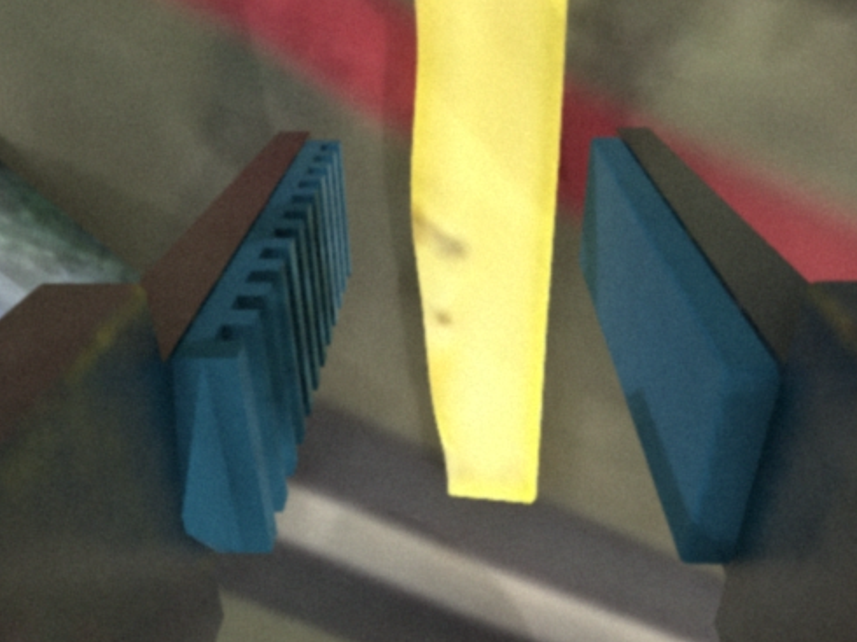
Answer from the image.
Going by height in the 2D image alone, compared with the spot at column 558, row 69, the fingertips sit lower.
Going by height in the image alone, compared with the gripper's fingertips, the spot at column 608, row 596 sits lower.
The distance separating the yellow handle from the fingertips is 8 mm.
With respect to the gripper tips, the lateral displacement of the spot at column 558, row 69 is 11 mm right.
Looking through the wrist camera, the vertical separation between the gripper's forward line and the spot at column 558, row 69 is 14 mm up.
